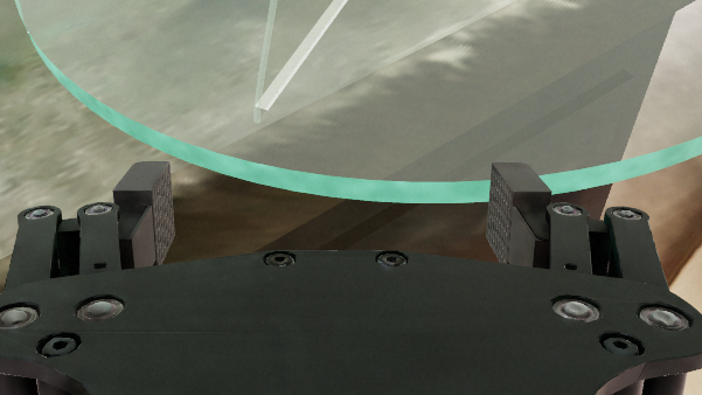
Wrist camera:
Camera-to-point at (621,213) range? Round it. It's 5 inches away.
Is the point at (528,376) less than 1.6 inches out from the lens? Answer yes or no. no
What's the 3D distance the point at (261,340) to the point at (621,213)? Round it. Straight line: 3 inches.
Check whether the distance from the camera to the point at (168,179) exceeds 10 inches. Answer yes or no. no
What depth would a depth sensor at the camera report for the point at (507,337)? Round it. Looks like 3 inches.
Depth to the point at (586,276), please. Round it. Roughly 4 inches from the viewpoint.
